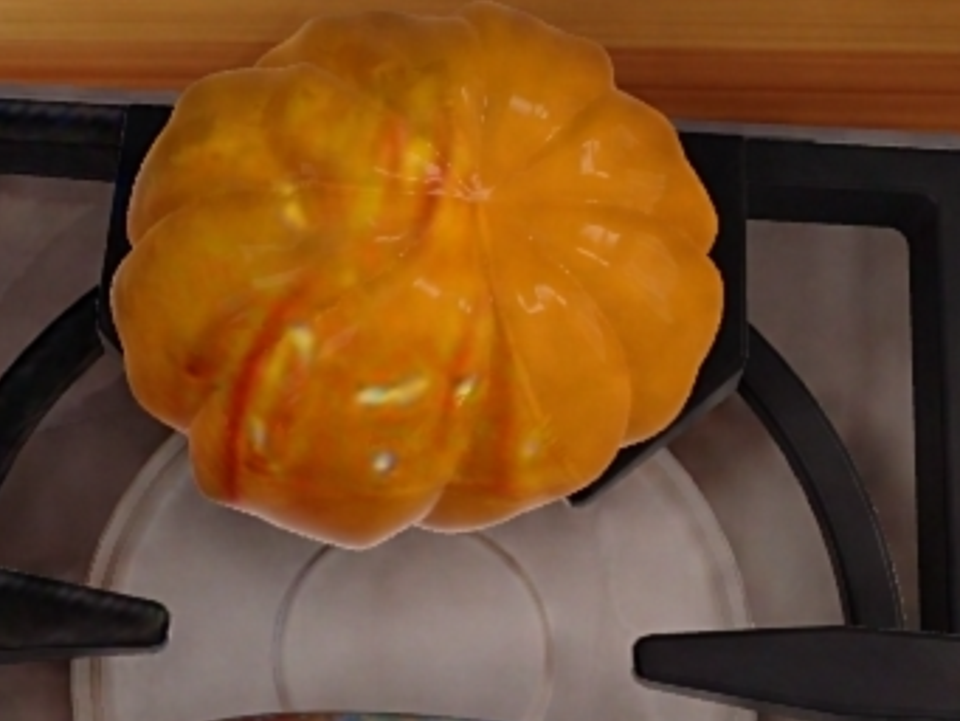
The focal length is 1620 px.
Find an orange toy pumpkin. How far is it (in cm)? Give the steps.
Position in the image: (505, 260)
Opposite edges: (146, 410), (675, 134)
Apparent span = sqrt((675 - 146)**2 + (410 - 134)**2) = 597 px
True span ~ 6.0 cm
Depth = focal length * true span / apparent span = 1620 * 6.0 / 597 = 16.3 cm
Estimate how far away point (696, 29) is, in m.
0.236
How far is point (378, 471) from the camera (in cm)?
15.4
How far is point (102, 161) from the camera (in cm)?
21.0
